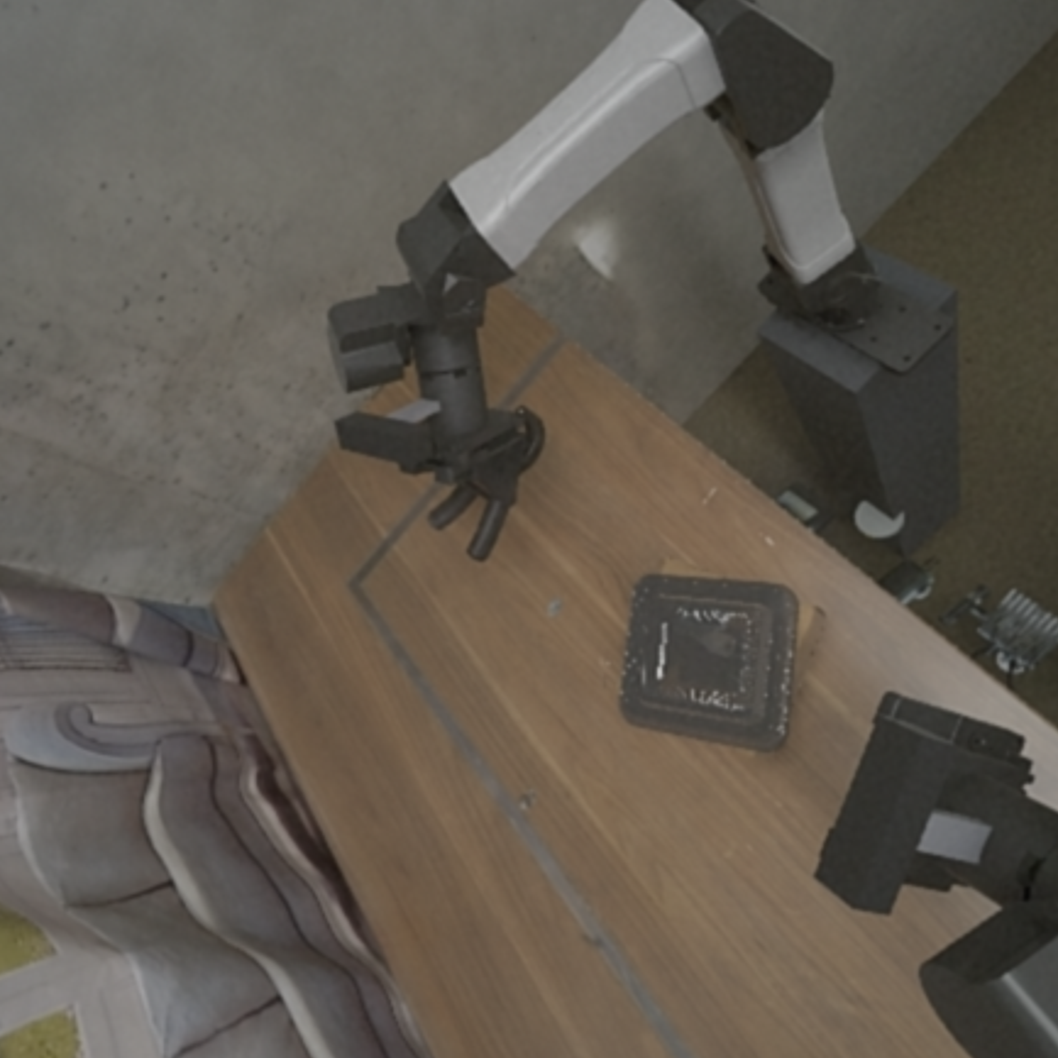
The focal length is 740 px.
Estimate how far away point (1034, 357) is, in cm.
145.3
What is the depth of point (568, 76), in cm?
103.0
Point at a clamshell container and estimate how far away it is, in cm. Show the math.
Location: (734, 673)
Endpoints: (625, 652), (793, 673)
Size in pixels = √((793 − 625)² + (673 − 652)²) = 169 px
Actual size ≈ 15.0 cm
Distance from the camera = focal length × actual size ÷ size in pixels = 740 × 15.0 ÷ 169 = 65.7 cm
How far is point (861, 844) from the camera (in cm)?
35.9
